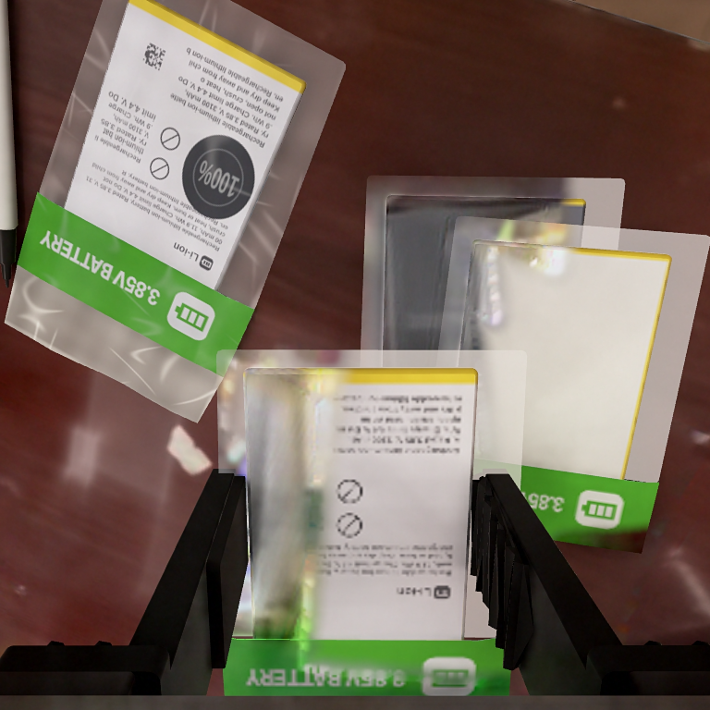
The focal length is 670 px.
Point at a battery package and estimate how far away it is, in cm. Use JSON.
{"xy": [155, 167], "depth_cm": 23.8}
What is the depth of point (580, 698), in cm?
9.4
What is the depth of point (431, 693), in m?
0.198
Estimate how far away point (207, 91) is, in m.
0.225
